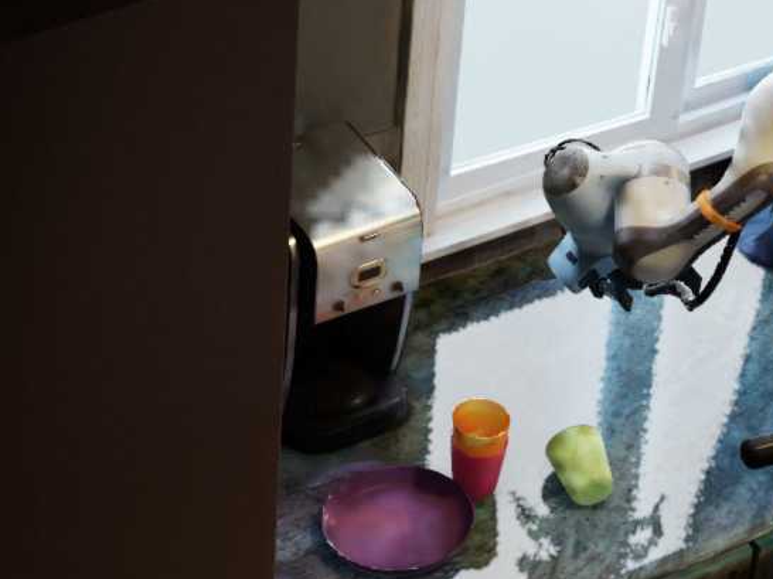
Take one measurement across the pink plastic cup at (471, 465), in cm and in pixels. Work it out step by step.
Actual size ≈ 6.4 cm
Edges: (451, 464), (501, 468)
Size in pixels = √((501 − 451)² + (468 − 464)²) = 50 px
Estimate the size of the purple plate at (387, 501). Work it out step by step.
Actual size ≈ 19.6 cm
Edges: (321, 520), (474, 520)
Size in pixels = 474 − 321 = 153 px
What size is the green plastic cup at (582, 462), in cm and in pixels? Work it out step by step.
Actual size ≈ 10.5 cm
Edges: (565, 428), (601, 501)
Size in pixels = √((601 − 565)² + (501 − 428)²) = 81 px
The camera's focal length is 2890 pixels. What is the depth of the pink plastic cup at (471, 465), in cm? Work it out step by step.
Depth = focal length × actual size / size in pixels = 2890 × 6.4 / 50 = 369.9 cm
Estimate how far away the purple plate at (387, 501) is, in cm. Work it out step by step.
Depth = focal length × actual size / size in pixels = 2890 × 19.6 / 153 = 370.2 cm
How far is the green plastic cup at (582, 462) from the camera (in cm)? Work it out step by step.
Depth = focal length × actual size / size in pixels = 2890 × 10.5 / 81 = 374.6 cm
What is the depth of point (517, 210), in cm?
412.2
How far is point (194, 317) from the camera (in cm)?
252.2
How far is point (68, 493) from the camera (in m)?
2.563
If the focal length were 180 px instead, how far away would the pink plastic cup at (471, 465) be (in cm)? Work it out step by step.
Depth = focal length × actual size / size in pixels = 180 × 6.4 / 50 = 23.0 cm
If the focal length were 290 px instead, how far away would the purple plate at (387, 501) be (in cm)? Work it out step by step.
Depth = focal length × actual size / size in pixels = 290 × 19.6 / 153 = 37.2 cm
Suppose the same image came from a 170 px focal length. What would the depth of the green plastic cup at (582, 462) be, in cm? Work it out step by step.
Depth = focal length × actual size / size in pixels = 170 × 10.5 / 81 = 22.0 cm
